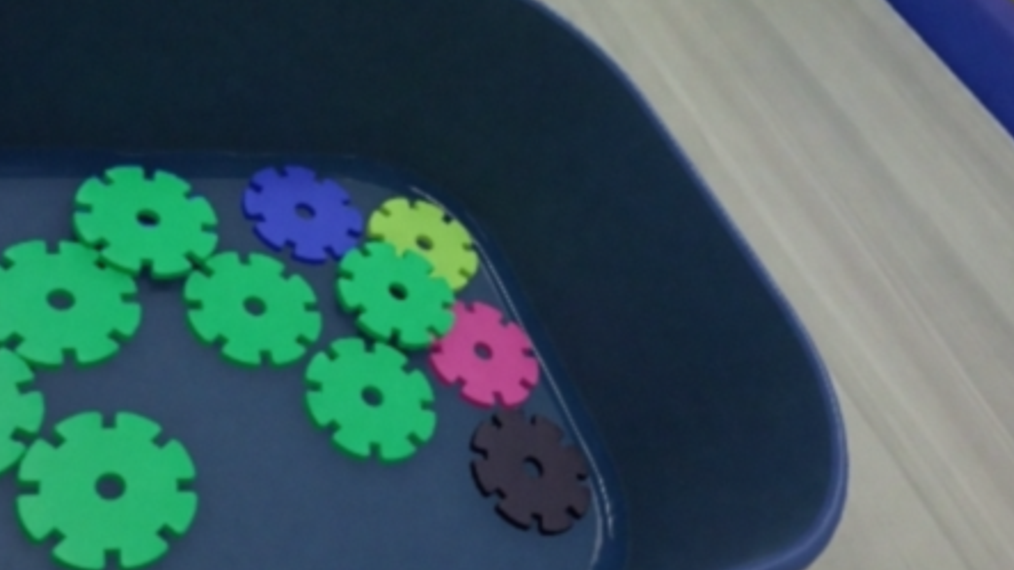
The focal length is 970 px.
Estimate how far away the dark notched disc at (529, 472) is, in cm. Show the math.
Actual span: about 3.2 cm
Endpoints: (484, 421), (574, 523)
Span in the image = sqrt((574 - 484)^2 + (523 - 421)^2) = 136 px
Depth = focal length * actual span / span in the image = 970 * 3.2 / 136 = 22.8 cm
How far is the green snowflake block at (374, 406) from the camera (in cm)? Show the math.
Actual span: about 2.9 cm
Endpoints: (320, 352), (409, 441)
Span in the image = sqrt((409 - 320)^2 + (441 - 352)^2) = 126 px
Depth = focal length * actual span / span in the image = 970 * 2.9 / 126 = 22.3 cm
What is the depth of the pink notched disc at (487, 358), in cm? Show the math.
Actual span: about 2.7 cm
Endpoints: (446, 334), (533, 386)
Span in the image = sqrt((533 - 446)^2 + (386 - 334)^2) = 101 px
Depth = focal length * actual span / span in the image = 970 * 2.7 / 101 = 25.9 cm
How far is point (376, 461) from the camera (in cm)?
21.7
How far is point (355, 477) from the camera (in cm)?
21.2
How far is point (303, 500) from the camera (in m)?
0.20
